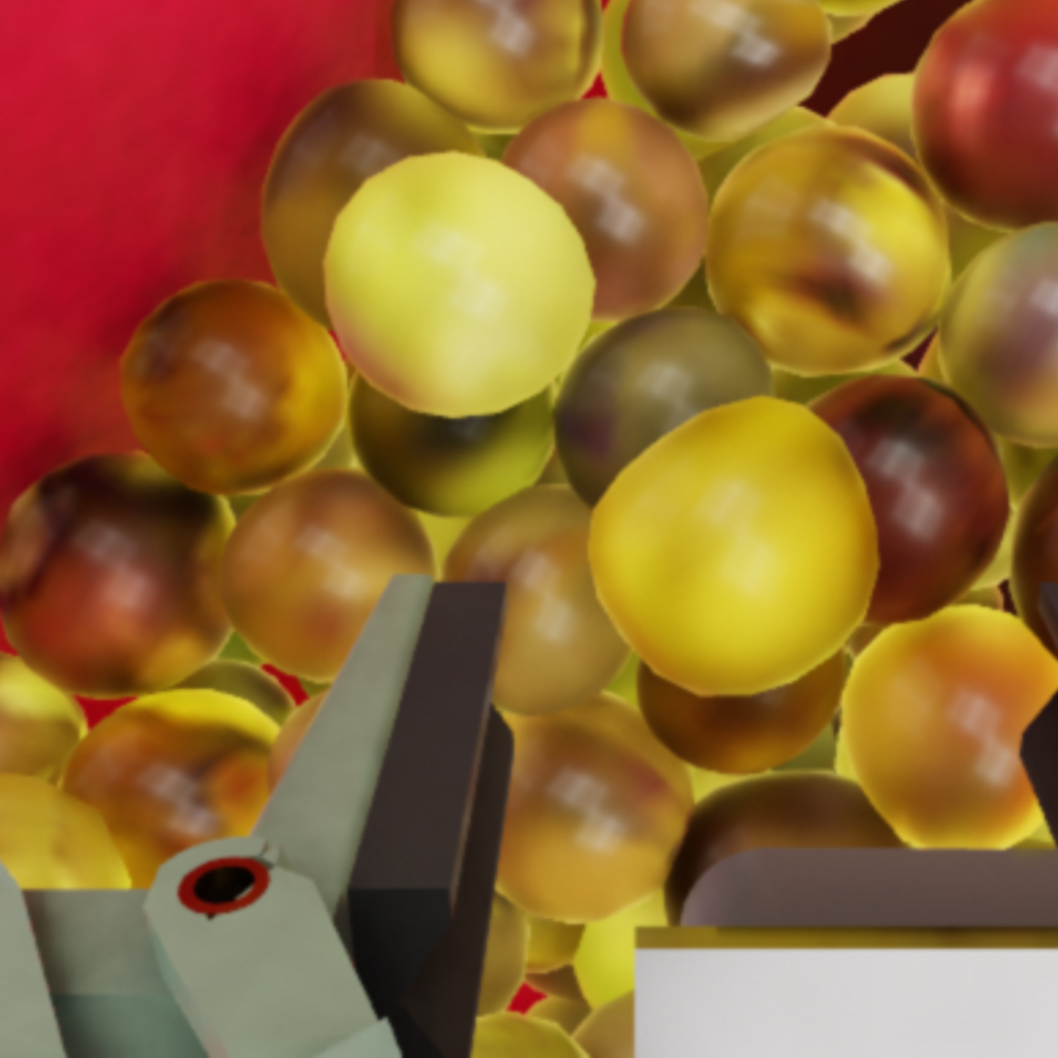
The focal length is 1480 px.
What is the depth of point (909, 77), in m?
0.25
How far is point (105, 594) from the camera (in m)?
0.21
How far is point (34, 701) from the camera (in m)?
0.22
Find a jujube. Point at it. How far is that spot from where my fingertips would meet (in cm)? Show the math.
Where the fingertips would meet: at (766, 649), depth ≈ 16.2 cm
Jujube: at (750, 570), depth ≈ 17.2 cm
Forward = object depth - fingertip depth = 17.2 - 16.2 = 1.0 cm
Right of the fingertips ≈ -0.1 cm
Down from the fingertips ≈ -0.8 cm
Straight-line distance = sqrt(forward^2 + right^2 + down^2) = sqrt(1.0^2 + (-0.1)^2 + (-0.8)^2) = 1.3 cm
